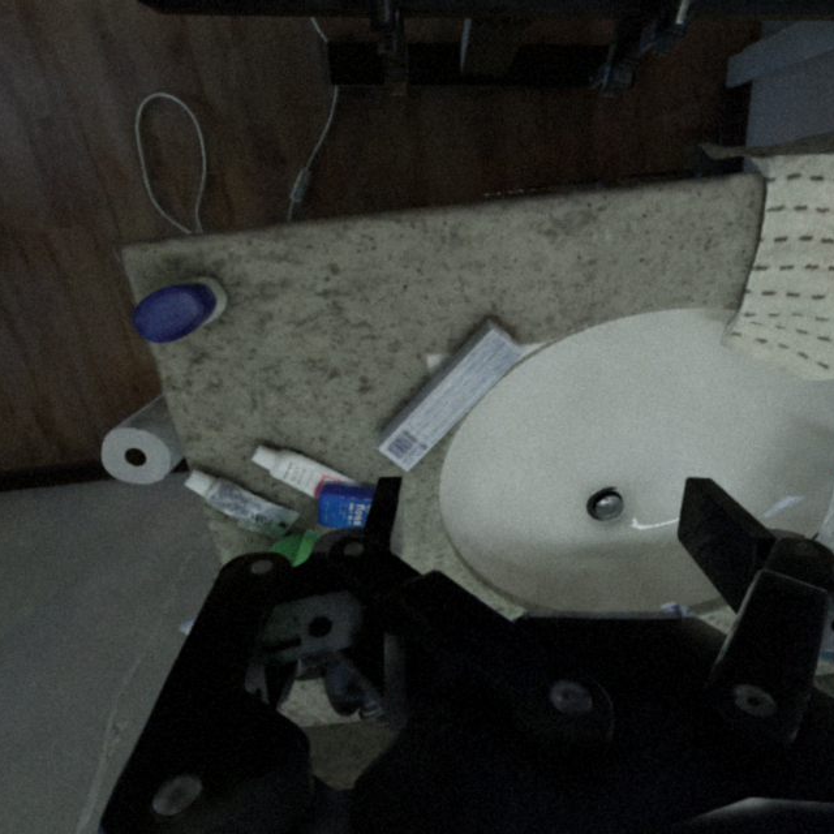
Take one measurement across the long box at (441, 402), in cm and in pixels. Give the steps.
Real size ≈ 14.5 cm
Edge pixels: (388, 457), (508, 334)
Apparent size = √((508 - 388)² + (457 - 334)²) = 172 px
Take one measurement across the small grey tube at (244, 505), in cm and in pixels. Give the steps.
Real size ≈ 8.4 cm
Edge pixels: (208, 488), (290, 527)
Apparent size = √((290 - 208)² + (527 - 488)²) = 91 px
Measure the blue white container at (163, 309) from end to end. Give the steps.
Real size ≈ 6.6 cm
Edge pixels: (136, 330), (221, 288)
Apparent size = √((221 - 136)² + (330 - 288)²) = 95 px
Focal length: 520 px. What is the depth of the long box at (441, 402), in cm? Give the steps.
Distance = focal length × real size / apparent size = 520 × 14.5 / 172 = 43.8 cm
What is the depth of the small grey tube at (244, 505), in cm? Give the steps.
Distance = focal length × real size / apparent size = 520 × 8.4 / 91 = 48.0 cm
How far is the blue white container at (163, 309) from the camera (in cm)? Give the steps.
Distance = focal length × real size / apparent size = 520 × 6.6 / 95 = 36.1 cm
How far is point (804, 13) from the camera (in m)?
0.392
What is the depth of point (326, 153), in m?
1.138
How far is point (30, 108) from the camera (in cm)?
108.9
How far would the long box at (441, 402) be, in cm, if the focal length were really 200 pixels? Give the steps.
Distance = focal length × real size / apparent size = 200 × 14.5 / 172 = 16.9 cm
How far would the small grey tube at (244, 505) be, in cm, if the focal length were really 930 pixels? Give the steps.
Distance = focal length × real size / apparent size = 930 × 8.4 / 91 = 85.8 cm
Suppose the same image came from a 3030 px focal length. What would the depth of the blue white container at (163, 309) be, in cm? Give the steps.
Distance = focal length × real size / apparent size = 3030 × 6.6 / 95 = 210.5 cm
